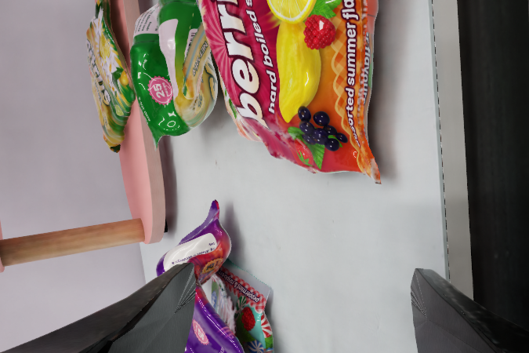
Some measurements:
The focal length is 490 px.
How far are the pincers' tips from point (252, 86)?
roughly 11.4 cm
Measure the gap from the fingertips to the green yellow candy bag at pixel (182, 100).
roughly 17.6 cm
How far across, left or right, is point (234, 198) from the jaws?
5.1 cm to the left
